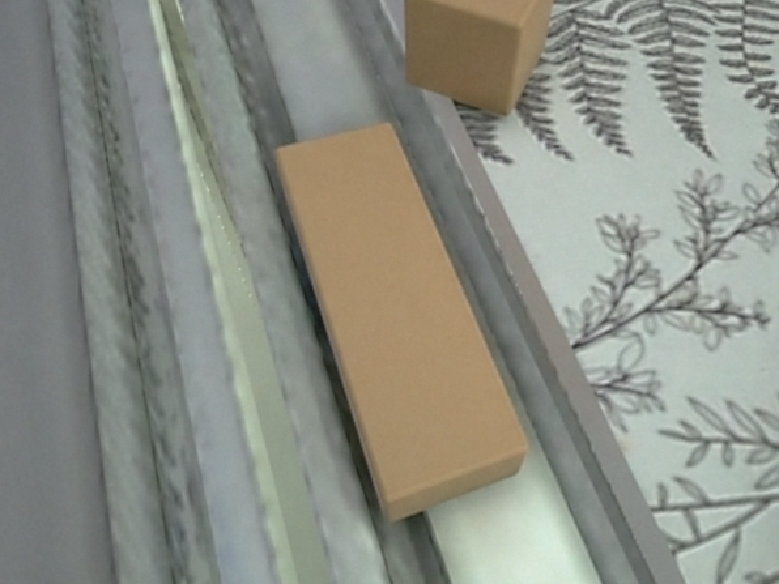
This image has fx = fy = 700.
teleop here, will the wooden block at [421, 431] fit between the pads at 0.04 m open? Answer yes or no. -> yes
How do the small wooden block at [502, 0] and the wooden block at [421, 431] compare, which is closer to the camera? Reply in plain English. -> The wooden block is nearer.
